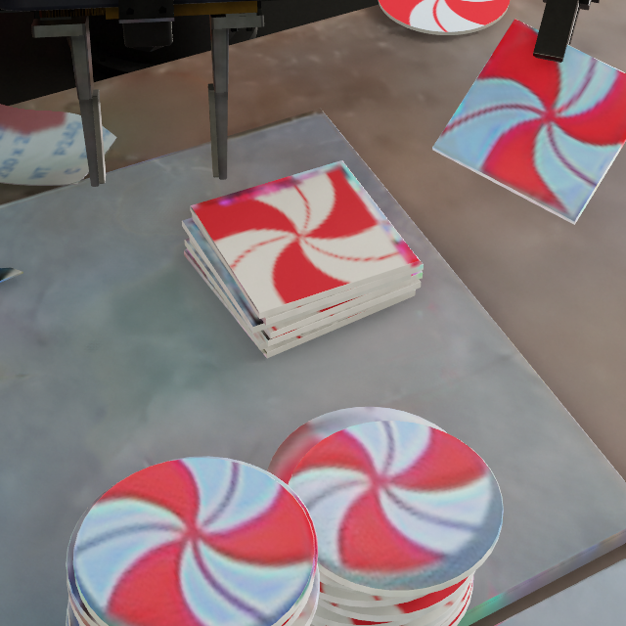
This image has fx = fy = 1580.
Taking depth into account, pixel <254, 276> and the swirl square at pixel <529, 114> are 21.4 centimeters apart.
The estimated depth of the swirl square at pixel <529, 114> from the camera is 97.5 centimeters.
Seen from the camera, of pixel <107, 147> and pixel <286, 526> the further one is pixel <107, 147>.
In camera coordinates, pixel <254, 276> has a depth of 88.7 centimeters.
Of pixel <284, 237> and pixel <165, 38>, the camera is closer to pixel <165, 38>.
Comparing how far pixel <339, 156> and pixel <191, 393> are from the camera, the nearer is pixel <191, 393>.
